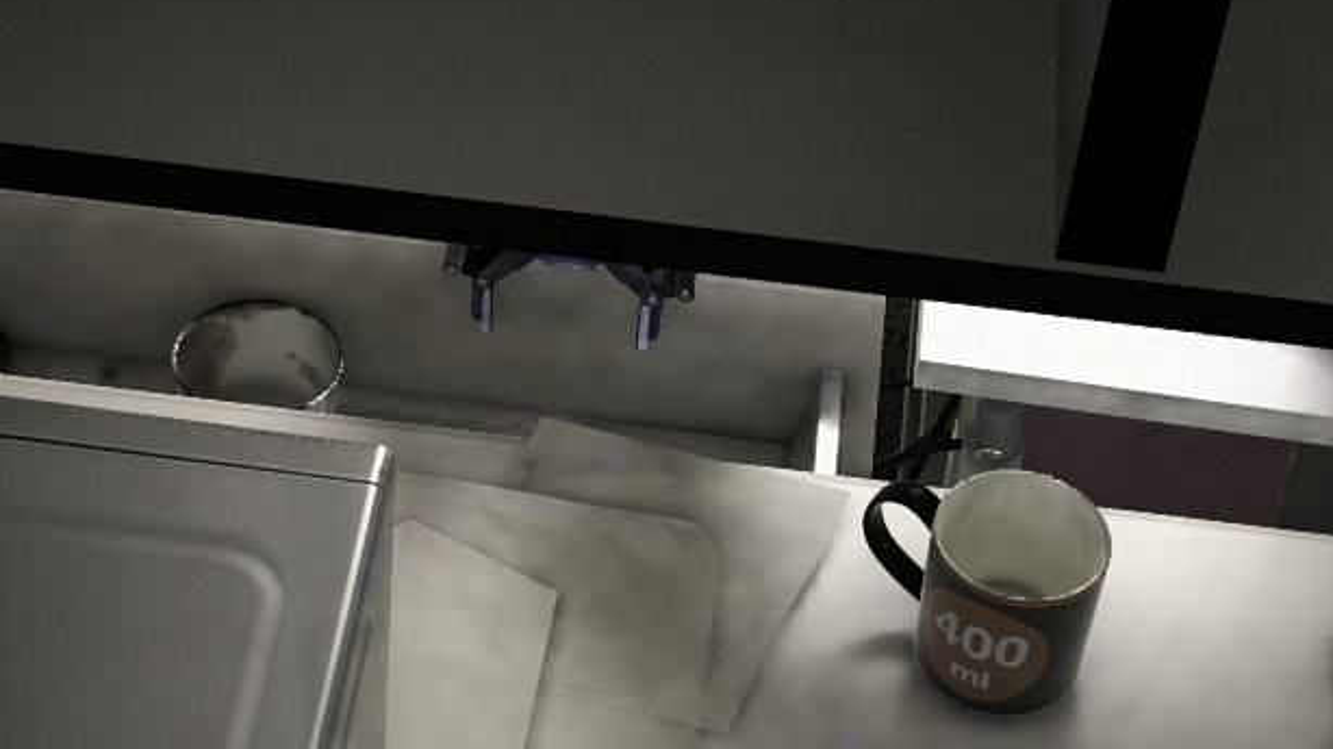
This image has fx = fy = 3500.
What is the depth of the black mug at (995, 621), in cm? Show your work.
Real size ≈ 12.3 cm
Endpoints: (980, 473), (1005, 716)
Apparent size = √((1005 - 980)² + (716 - 473)²) = 244 px
Distance from the camera = focal length × real size / apparent size = 3500 × 12.3 / 244 = 176.4 cm
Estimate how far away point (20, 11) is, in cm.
104.5
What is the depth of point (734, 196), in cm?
102.0
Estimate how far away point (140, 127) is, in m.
1.013
